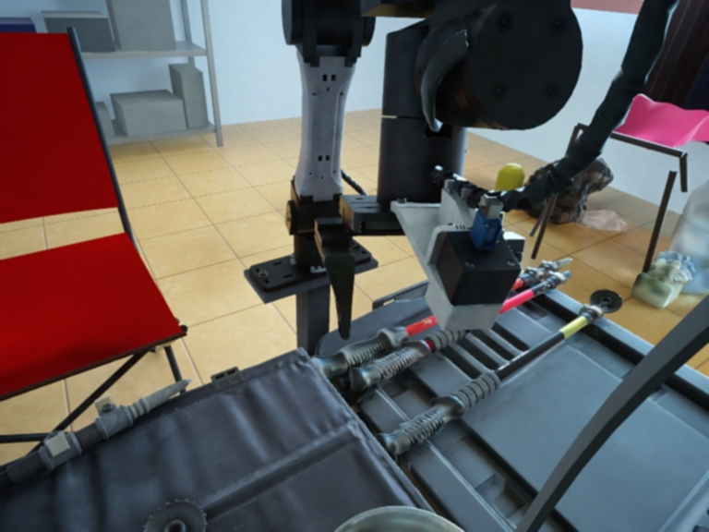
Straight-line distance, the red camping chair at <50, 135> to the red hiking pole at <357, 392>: eighty-three centimetres.
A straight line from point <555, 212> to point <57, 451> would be two hundred two centimetres long.
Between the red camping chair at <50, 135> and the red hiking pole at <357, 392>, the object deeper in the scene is the red camping chair.
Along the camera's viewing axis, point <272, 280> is sixty-eight centimetres out.
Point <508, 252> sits twenty-one centimetres from the camera.
